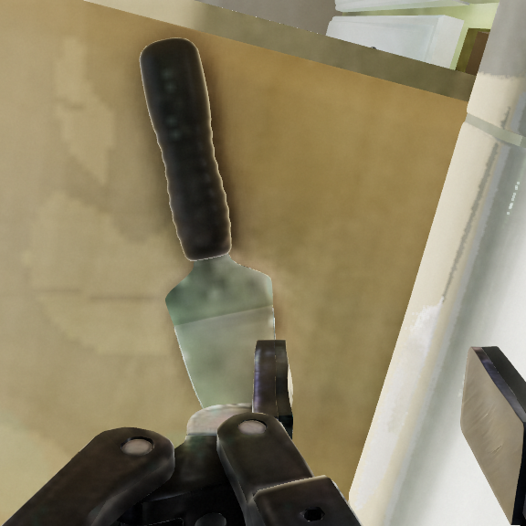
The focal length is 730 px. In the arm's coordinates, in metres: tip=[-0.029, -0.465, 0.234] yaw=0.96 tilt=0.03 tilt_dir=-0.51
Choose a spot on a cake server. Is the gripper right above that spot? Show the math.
Cake server: at (208, 299)
Where the gripper would land: (310, 180)
Error right in the picture ≈ -0.053 m
Error up in the picture ≈ -0.065 m
Picture right, in the arm's axes = (cos(yaw), sin(yaw)) = (cos(0.96), sin(0.96)) = (0.574, 0.819)
Picture up, in the arm's axes = (-sin(yaw), cos(yaw)) = (-0.819, 0.574)
Move = error right × picture right + error up × picture up = -0.053 × (0.574, 0.819) + (-0.065) × (-0.819, 0.574) = (0.023, -0.081) m
Target = tip + move = (-0.029, -0.465) + (0.023, -0.081) = (-0.006, -0.546) m
Length of the move = √(0.023² + (-0.081)²) = 0.084 m
Lined up (within 0.02 m)? 0.084 ≥ 0.02, so no
